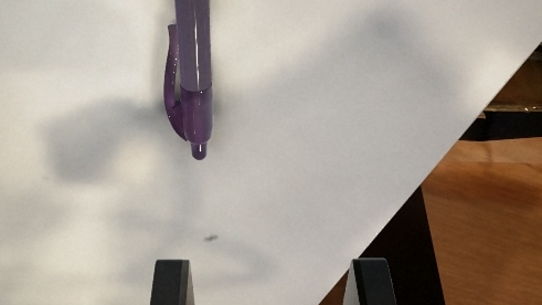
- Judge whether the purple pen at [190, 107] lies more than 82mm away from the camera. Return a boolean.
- true
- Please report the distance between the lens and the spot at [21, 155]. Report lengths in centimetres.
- About 23.1cm from the camera.
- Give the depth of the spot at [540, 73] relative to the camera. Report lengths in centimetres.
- About 46.5cm.
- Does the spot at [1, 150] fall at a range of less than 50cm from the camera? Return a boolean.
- true
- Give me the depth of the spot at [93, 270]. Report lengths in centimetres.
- 27.6cm.
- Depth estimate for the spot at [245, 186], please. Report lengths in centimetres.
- 23.7cm from the camera.
